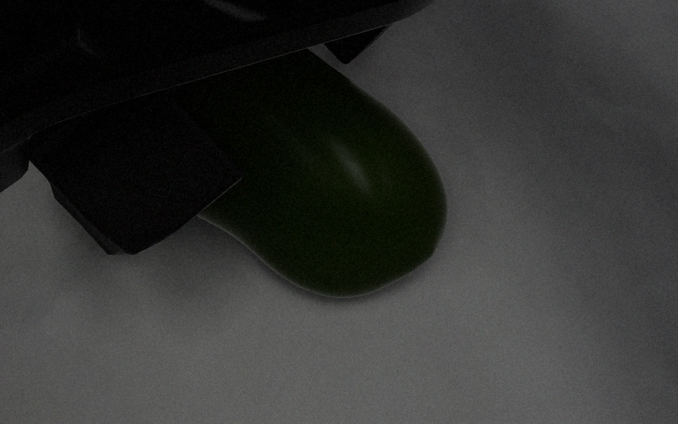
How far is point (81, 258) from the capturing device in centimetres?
20.8

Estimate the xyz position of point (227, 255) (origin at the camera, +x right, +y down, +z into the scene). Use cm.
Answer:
(-2.7, 1.1, 21.0)

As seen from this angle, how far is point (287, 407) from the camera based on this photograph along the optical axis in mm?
189

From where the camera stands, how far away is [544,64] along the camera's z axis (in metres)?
0.250

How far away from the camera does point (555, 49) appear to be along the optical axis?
0.833 feet

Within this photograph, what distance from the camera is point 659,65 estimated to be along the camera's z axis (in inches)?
9.90

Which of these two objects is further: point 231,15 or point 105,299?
point 105,299

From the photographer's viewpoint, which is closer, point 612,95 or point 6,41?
point 6,41

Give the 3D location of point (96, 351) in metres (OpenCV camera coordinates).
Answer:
(-0.054, 0.031, 0.194)

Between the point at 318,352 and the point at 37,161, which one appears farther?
the point at 318,352

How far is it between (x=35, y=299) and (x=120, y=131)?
8.4 centimetres

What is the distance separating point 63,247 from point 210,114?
54 millimetres

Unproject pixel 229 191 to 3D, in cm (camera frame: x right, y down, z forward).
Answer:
(-2.3, -0.4, 18.7)

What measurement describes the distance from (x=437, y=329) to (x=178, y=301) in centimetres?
6.0

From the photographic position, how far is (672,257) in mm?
214

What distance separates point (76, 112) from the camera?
0.113 metres

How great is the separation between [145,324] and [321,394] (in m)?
0.044

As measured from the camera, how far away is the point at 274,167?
0.181 meters

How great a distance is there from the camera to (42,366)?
0.192 m

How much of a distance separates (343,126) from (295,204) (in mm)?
19

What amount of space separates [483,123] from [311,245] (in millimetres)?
77

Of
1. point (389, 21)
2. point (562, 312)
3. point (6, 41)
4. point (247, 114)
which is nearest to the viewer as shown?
point (6, 41)

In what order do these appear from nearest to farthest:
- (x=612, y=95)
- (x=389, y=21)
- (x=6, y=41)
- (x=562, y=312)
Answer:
(x=6, y=41)
(x=389, y=21)
(x=562, y=312)
(x=612, y=95)
